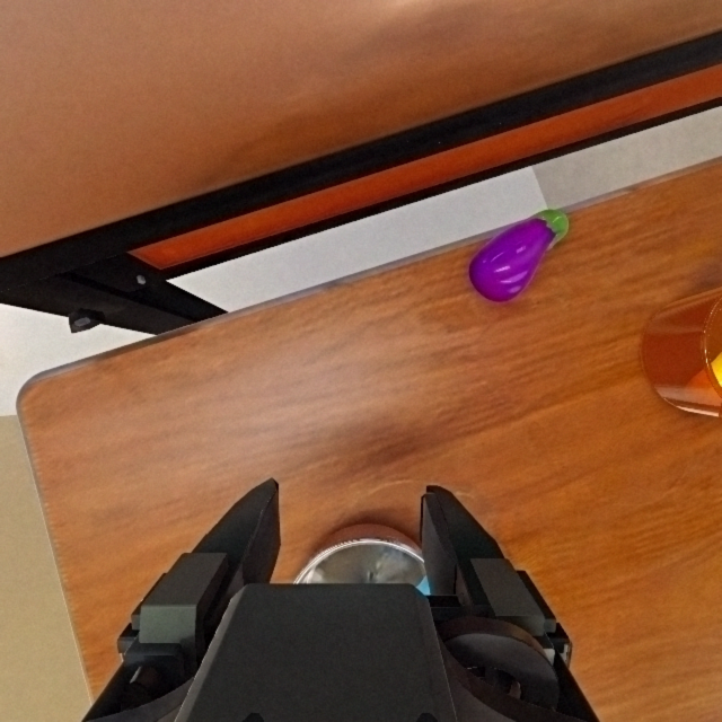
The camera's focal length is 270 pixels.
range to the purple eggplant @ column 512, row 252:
0.168m.
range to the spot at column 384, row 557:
0.177m.
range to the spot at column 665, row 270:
0.192m.
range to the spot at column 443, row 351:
0.187m.
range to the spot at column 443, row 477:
0.182m.
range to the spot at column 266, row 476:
0.180m.
